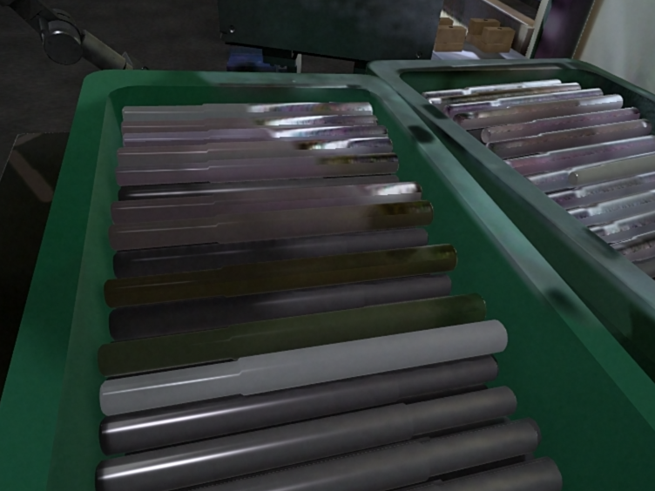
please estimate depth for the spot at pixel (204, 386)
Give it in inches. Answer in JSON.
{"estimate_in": 6.1}
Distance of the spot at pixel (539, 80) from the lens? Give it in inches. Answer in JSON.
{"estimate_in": 14.8}
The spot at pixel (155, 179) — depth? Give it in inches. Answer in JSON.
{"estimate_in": 9.2}
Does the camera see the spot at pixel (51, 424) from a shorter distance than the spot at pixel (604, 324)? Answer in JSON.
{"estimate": true}
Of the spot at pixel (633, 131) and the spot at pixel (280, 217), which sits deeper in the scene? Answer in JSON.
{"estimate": "spot at pixel (633, 131)"}
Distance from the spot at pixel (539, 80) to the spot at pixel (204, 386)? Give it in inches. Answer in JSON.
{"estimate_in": 13.6}
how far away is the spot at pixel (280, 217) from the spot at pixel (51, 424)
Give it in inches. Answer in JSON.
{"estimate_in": 4.6}
